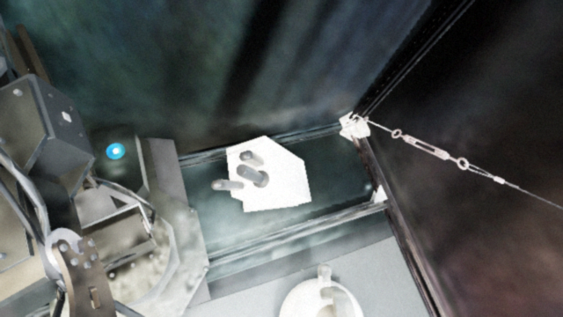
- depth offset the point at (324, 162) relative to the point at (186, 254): 5.3 in
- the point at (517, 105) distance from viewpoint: 13.7 in
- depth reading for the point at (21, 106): 6.7 in
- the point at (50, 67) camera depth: 13.8 in
